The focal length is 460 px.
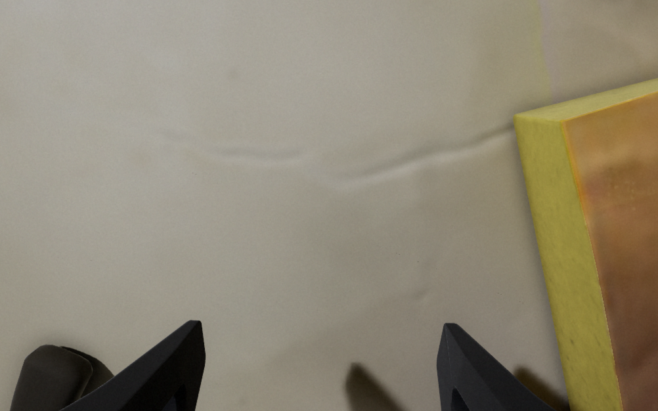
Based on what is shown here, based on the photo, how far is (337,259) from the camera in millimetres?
178

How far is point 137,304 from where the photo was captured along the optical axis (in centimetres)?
18.2

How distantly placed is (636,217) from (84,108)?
188 mm

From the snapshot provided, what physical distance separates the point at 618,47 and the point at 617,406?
12.3 cm

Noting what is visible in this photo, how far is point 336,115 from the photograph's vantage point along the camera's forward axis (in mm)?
168

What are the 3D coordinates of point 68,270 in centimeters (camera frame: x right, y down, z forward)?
(-10.3, 2.6, 18.0)

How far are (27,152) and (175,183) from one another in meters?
0.06

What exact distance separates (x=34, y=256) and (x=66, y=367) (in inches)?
1.76

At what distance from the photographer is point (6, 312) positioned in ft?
0.60

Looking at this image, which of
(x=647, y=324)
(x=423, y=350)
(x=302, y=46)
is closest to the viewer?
(x=647, y=324)

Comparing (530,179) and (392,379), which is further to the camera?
(392,379)

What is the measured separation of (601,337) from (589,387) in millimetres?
31

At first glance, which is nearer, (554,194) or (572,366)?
(554,194)

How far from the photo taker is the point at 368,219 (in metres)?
0.17

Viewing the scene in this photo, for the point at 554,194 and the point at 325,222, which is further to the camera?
the point at 325,222

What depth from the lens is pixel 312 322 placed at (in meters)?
0.18

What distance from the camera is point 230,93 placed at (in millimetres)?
167

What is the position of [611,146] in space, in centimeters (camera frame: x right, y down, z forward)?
(8.2, -1.7, 13.2)

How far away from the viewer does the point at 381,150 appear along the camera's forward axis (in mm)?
171

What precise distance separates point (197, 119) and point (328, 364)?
0.360ft

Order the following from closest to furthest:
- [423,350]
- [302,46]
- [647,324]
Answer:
[647,324] < [302,46] < [423,350]

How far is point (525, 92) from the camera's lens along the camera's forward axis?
6.56 inches

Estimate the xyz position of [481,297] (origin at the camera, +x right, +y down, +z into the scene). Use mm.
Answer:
(61, 36, 181)
